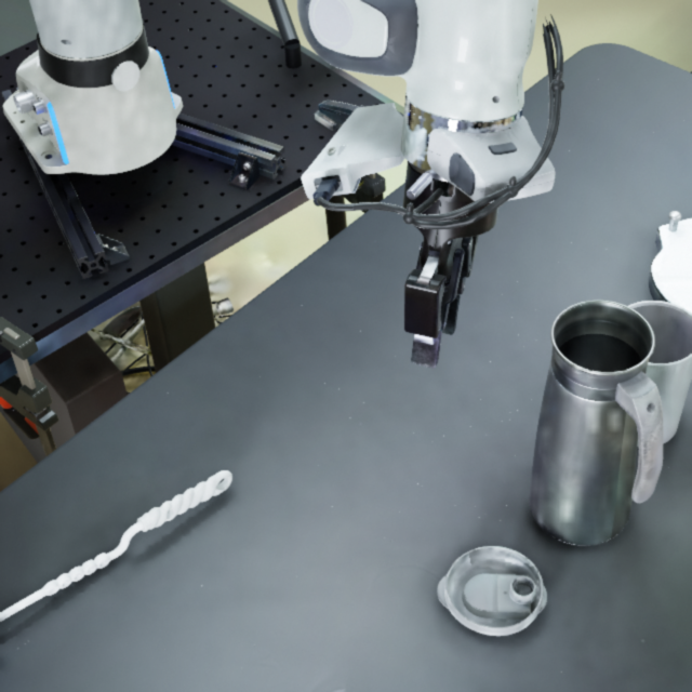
Can you tell how far the brush at (211,489) is from the camera? 4.0ft
What's the distance from my viewpoint to the tall silver container at (581,489)? 3.7ft
For this image, determine the depth of the bottle lid at (495,593). 3.8ft
I'm trying to figure out if the spot at pixel (250,116) or the spot at pixel (482,373) is closer to the camera. Which? the spot at pixel (482,373)
depth of the spot at pixel (478,616) 3.8ft
What depth does the camera see the spot at pixel (156,43) at? 5.6ft
The tall silver container at (581,489) is how far from the bottle lid at (495,593)? 0.4ft
What is the distance between the camera and the spot at pixel (26,111)? 4.8ft
